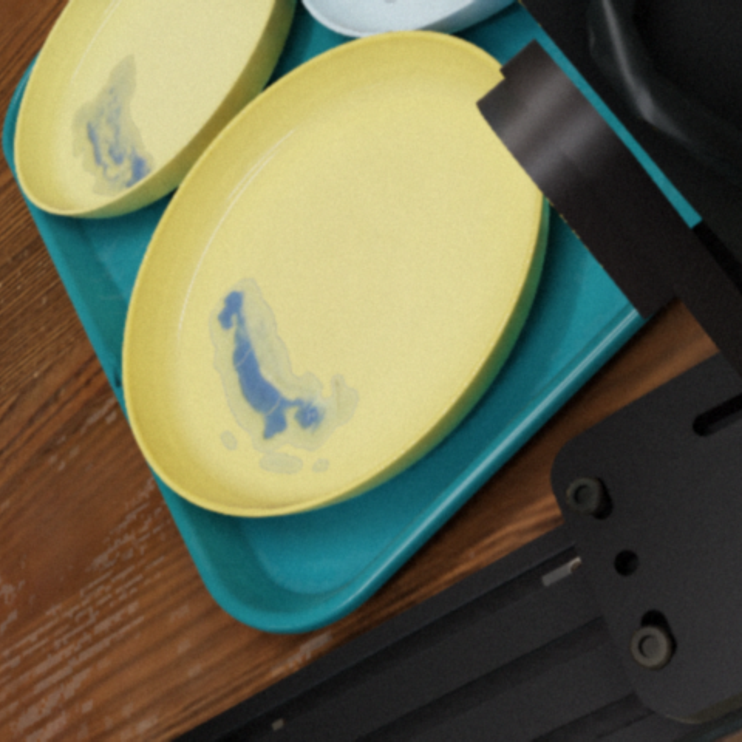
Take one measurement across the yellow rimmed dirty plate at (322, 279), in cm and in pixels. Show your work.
Physical size ≈ 18.4 cm
Edges: (190, 502), (489, 54)
Size in pixels = √((489 − 190)² + (502 − 54)²) = 539 px
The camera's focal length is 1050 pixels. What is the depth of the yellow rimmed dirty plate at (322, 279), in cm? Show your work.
Depth = focal length × physical size ÷ size in pixels = 1050 × 18.4 ÷ 539 = 35.8 cm
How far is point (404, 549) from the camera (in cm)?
30.4
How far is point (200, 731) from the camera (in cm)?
32.8
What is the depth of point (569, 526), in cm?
25.0
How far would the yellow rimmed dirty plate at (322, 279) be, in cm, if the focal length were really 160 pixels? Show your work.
Depth = focal length × physical size ÷ size in pixels = 160 × 18.4 ÷ 539 = 5.5 cm
